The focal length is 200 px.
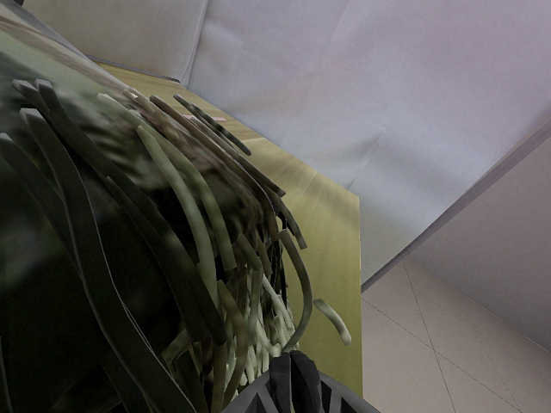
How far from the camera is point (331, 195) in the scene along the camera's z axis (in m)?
0.42

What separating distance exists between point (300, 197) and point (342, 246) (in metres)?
0.11

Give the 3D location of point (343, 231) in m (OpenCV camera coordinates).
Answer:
(0.106, 0.038, 0.312)

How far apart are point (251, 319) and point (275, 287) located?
4.4cm

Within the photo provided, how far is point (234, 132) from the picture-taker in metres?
0.45

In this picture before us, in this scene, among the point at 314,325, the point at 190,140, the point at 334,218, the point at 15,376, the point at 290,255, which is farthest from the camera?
the point at 334,218

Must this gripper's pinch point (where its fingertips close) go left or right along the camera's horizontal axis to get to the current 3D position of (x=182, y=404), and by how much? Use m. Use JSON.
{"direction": "left", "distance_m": 0.019}

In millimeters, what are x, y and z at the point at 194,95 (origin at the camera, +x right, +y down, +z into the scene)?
(-219, -298, 538)

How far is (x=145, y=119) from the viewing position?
0.224 feet

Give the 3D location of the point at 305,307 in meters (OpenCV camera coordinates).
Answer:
(0.009, 0.031, 0.061)

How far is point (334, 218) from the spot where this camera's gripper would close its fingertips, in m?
0.28

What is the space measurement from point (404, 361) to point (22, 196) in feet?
5.25

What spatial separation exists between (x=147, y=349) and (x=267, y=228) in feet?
0.20

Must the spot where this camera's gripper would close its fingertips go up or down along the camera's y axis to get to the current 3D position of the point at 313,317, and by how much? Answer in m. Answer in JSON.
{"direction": "down", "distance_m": 0.026}

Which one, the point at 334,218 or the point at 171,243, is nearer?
the point at 171,243

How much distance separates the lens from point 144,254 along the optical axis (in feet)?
0.14

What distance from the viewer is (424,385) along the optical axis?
1070 millimetres

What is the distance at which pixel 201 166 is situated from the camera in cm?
6.7

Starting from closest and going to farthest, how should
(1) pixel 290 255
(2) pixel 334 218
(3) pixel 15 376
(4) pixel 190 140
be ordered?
(3) pixel 15 376 < (1) pixel 290 255 < (4) pixel 190 140 < (2) pixel 334 218

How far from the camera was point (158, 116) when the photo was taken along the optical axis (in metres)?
0.06

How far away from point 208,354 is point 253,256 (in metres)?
0.04

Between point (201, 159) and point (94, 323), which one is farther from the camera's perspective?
point (201, 159)

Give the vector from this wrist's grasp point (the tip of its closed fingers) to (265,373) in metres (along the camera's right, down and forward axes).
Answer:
(-0.009, -0.011, -0.012)

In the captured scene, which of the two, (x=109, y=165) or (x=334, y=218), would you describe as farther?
(x=334, y=218)

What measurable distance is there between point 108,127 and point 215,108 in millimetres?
551

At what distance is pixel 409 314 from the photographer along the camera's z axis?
1.50 meters

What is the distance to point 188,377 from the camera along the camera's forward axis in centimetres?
4.4
